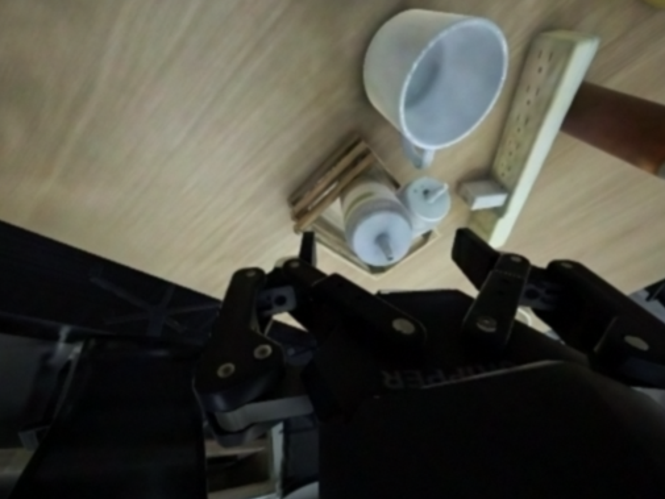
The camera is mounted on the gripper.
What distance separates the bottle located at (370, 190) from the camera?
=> Roughly 0.193 m from the viewpoint.
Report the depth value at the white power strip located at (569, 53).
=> Around 0.219 m.
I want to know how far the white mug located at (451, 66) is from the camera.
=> About 0.220 m from the camera.
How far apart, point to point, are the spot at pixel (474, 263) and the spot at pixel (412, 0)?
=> Best guess: 0.219 m.
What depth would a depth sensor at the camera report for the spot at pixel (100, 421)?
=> About 0.750 m.
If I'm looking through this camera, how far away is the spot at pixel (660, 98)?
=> Looks like 0.336 m.
